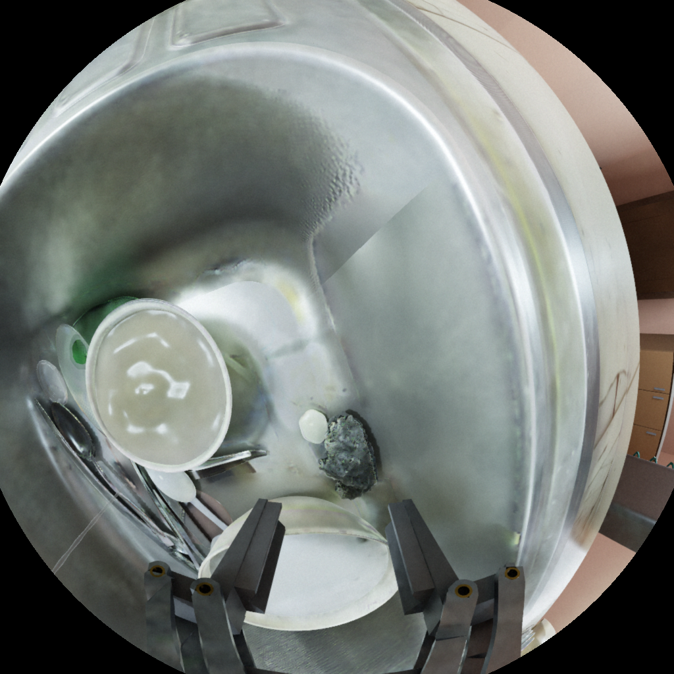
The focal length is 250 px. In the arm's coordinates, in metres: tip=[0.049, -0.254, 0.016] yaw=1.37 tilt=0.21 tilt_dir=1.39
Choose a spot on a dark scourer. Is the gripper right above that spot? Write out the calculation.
Dark scourer: at (344, 458)
Where the gripper would land: (313, 445)
Offset right in the picture ≈ 0.018 m
Offset up in the picture ≈ 0.005 m, after correcting for the viewing angle (in raw pixels, the point is below the landing spot)
Picture right, in the arm's axes = (cos(yaw), sin(yaw)) = (cos(1.37), sin(1.37)) = (0.199, 0.980)
Picture up, in the arm's axes = (-sin(yaw), cos(yaw)) = (-0.980, 0.199)
Move = offset right · picture right + offset up · picture up = 0.018 · (0.199, 0.980) + 0.005 · (-0.980, 0.199) = (-0.001, 0.019) m
Target = tip + move = (0.049, -0.254) + (-0.001, 0.019) = (0.048, -0.235) m
Length of the move = √((-0.001)² + 0.019²) = 0.019 m
Lined up (within 0.02 m)? 0.019 < 0.02, so yes
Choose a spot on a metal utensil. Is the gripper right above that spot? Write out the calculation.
Metal utensil: at (157, 503)
Where the gripper would land: (313, 445)
Offset right in the picture ≈ -0.153 m
Offset up in the picture ≈ -0.063 m
Picture right, in the arm's axes = (cos(yaw), sin(yaw)) = (cos(1.37), sin(1.37)) = (0.199, 0.980)
Picture up, in the arm's axes = (-sin(yaw), cos(yaw)) = (-0.980, 0.199)
Move = offset right · picture right + offset up · picture up = -0.153 · (0.199, 0.980) + (-0.063) · (-0.980, 0.199) = (0.031, -0.162) m
Target = tip + move = (0.049, -0.254) + (0.031, -0.162) = (0.080, -0.416) m
Length of the move = √(0.031² + (-0.162)²) = 0.165 m
Lined up (within 0.02 m)? 0.165 ≥ 0.02, so no
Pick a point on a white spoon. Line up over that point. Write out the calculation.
White spoon: at (176, 481)
Where the gripper would land: (313, 445)
Offset right in the picture ≈ -0.121 m
Offset up in the picture ≈ -0.030 m
Picture right, in the arm's axes = (cos(yaw), sin(yaw)) = (cos(1.37), sin(1.37)) = (0.199, 0.980)
Picture up, in the arm's axes = (-sin(yaw), cos(yaw)) = (-0.980, 0.199)
Move = offset right · picture right + offset up · picture up = -0.121 · (0.199, 0.980) + (-0.030) · (-0.980, 0.199) = (0.005, -0.125) m
Target = tip + move = (0.049, -0.254) + (0.005, -0.125) = (0.054, -0.379) m
Length of the move = √(0.005² + (-0.125)²) = 0.125 m
Lined up to begin with (within 0.02 m)? 0.125 ≥ 0.02, so no
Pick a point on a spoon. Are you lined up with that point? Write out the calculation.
Spoon: at (76, 428)
Where the gripper would land: (313, 445)
Offset right in the picture ≈ -0.245 m
Offset up in the picture ≈ 0.001 m
Picture right, in the arm's axes = (cos(yaw), sin(yaw)) = (cos(1.37), sin(1.37)) = (0.199, 0.980)
Picture up, in the arm's axes = (-sin(yaw), cos(yaw)) = (-0.980, 0.199)
Move = offset right · picture right + offset up · picture up = -0.245 · (0.199, 0.980) + 0.001 · (-0.980, 0.199) = (-0.050, -0.240) m
Target = tip + move = (0.049, -0.254) + (-0.050, -0.240) = (-0.001, -0.494) m
Length of the move = √((-0.050)² + (-0.240)²) = 0.245 m
Lined up (within 0.02 m)? 0.245 ≥ 0.02, so no
